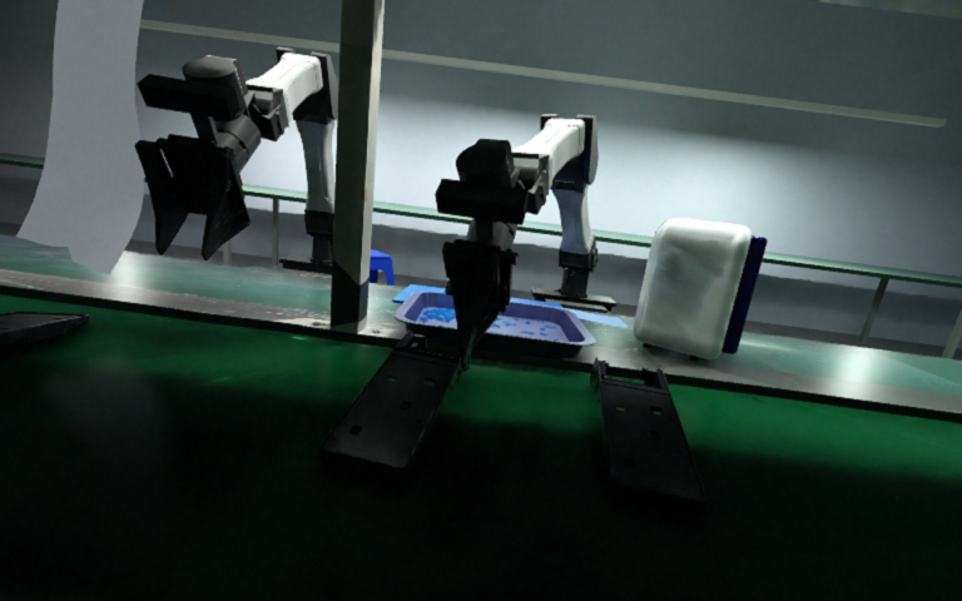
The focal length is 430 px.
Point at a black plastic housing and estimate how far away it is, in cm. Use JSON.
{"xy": [385, 423], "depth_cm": 37.8}
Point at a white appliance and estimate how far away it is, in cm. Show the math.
Location: (693, 257)
Edges: (680, 351), (715, 221)
Size in the image = √((715 − 680)² + (351 − 221)²) = 135 px
Actual size ≈ 19.9 cm
Distance from the camera = focal length × actual size / size in the image = 430 × 19.9 / 135 = 63.4 cm
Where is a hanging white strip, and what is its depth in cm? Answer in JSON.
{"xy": [77, 185], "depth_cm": 55.0}
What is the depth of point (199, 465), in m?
0.329
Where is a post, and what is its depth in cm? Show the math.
Location: (350, 234)
Edges: (335, 165), (375, 167)
Size in the image = √((375 − 335)² + (167 − 165)²) = 40 px
Actual size ≈ 5.1 cm
Distance from the camera = focal length × actual size / size in the image = 430 × 5.1 / 40 = 54.8 cm
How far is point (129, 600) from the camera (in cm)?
22.6
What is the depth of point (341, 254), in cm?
56.8
